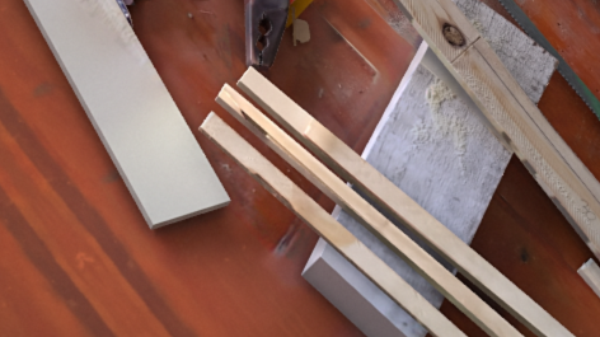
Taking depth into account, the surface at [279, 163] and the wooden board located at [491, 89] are 17.5 centimetres apart.
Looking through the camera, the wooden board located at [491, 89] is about 99.8 centimetres away.
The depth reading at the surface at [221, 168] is 92.0 centimetres.
